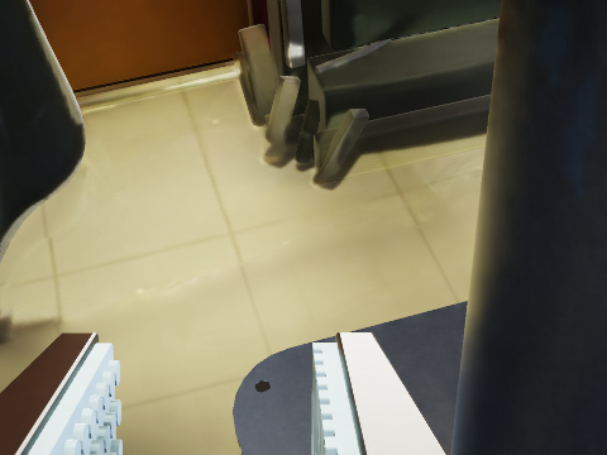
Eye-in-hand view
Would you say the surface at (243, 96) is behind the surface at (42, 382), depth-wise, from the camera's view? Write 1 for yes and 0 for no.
1
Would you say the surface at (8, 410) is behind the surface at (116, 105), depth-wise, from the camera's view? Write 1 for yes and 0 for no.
0
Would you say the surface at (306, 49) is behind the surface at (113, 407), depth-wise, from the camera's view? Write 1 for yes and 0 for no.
1
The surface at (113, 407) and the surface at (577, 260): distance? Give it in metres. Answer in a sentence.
The segment joining the surface at (113, 407) and the surface at (577, 260) has a length of 0.325 metres.
